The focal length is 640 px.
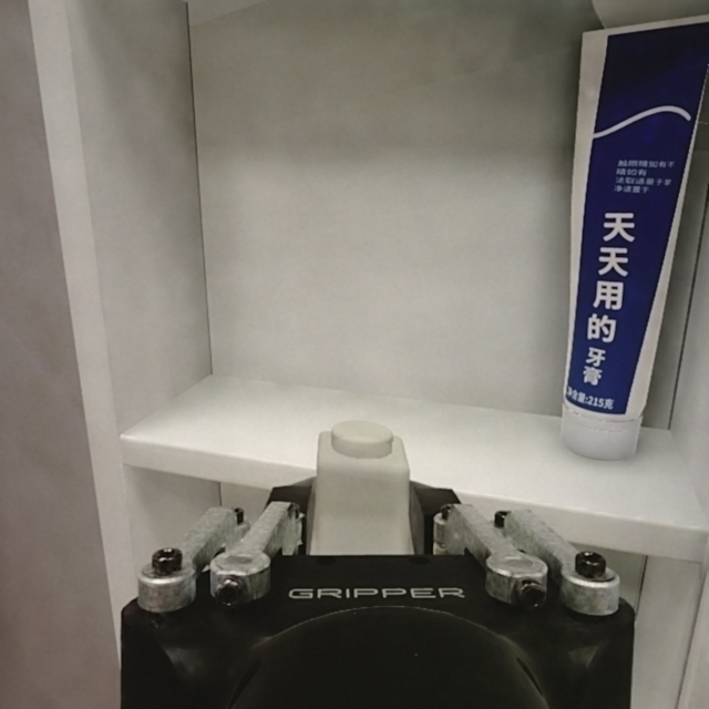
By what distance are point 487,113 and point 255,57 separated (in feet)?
0.406

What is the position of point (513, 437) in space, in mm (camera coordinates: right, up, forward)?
(79, -41, 316)

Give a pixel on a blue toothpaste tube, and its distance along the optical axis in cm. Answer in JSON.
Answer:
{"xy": [614, 269], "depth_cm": 26.8}

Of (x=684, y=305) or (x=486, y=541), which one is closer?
(x=486, y=541)

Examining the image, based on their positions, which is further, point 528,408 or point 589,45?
point 528,408

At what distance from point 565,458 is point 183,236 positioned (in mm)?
229

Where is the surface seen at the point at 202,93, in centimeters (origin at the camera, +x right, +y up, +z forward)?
(-8.2, 14.1, 34.4)

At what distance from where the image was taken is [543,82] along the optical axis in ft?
0.966

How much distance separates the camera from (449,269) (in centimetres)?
33.3

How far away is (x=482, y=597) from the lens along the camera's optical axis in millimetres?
124

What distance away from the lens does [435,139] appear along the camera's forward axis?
0.316 meters

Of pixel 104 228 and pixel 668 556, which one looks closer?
pixel 668 556

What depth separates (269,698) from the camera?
0.263 feet

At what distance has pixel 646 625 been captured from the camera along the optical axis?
0.335 meters

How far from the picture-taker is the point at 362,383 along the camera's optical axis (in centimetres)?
36.8

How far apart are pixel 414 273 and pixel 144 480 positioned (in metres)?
0.180

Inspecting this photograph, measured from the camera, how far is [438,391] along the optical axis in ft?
1.166

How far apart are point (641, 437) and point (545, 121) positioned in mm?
160
